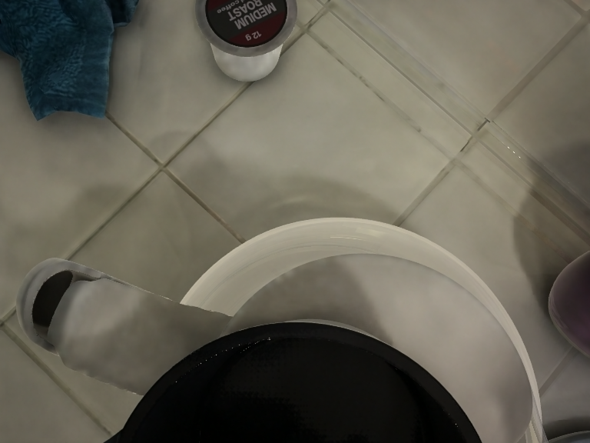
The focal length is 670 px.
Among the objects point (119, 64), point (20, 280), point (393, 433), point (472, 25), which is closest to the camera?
point (393, 433)

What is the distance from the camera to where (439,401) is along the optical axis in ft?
0.418

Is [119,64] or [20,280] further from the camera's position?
[119,64]

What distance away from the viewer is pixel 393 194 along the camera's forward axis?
0.358 meters

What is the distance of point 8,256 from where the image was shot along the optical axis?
33.8cm

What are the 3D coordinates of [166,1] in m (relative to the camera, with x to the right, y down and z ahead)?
(-0.072, -0.123, 0.373)

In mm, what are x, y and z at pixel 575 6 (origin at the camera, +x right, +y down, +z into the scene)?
(107, -82, 256)

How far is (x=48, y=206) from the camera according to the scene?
0.345m

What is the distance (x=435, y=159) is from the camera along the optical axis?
36.4 cm

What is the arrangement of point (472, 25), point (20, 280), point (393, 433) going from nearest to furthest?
point (393, 433), point (472, 25), point (20, 280)

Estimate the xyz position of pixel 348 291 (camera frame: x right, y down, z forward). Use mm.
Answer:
(16, 21, 204)

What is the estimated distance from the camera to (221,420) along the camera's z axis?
0.188m

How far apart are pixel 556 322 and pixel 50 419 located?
0.254 metres

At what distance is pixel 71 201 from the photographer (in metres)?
0.346

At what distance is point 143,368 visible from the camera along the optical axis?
0.195 meters

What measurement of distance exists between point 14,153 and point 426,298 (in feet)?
0.798

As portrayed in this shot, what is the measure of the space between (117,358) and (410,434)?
8.6 cm

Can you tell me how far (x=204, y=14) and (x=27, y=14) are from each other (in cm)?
9.3

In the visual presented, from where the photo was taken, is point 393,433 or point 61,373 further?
point 61,373

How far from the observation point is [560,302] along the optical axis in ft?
1.042

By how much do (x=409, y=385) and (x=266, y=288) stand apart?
5.0 cm

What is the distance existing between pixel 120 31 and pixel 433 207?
0.195 m

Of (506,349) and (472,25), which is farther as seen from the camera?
(472,25)
